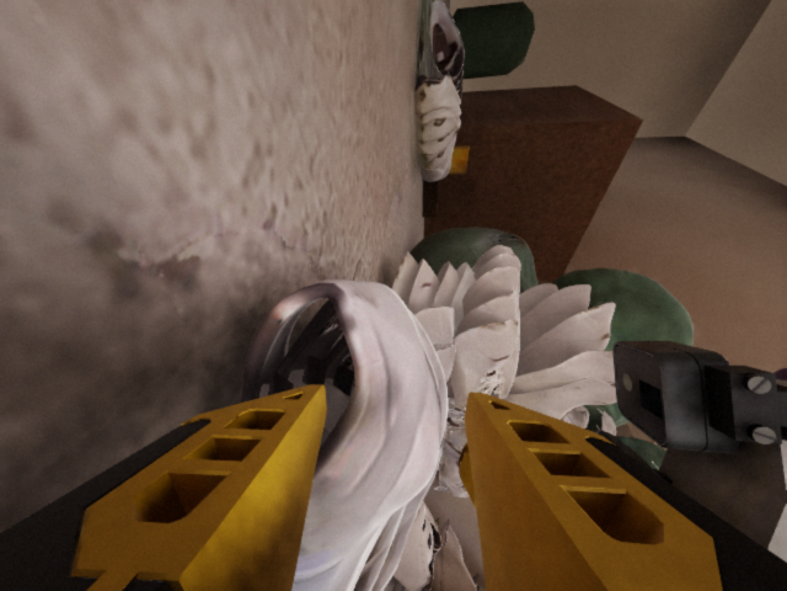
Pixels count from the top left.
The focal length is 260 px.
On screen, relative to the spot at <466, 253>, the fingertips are lower.
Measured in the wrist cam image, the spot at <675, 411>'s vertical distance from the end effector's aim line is 0.018 m down.
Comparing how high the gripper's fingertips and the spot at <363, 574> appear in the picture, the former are higher.
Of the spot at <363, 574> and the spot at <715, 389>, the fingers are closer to the spot at <715, 389>.
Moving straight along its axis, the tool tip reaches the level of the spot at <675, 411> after 0.014 m.
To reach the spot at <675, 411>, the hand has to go right.
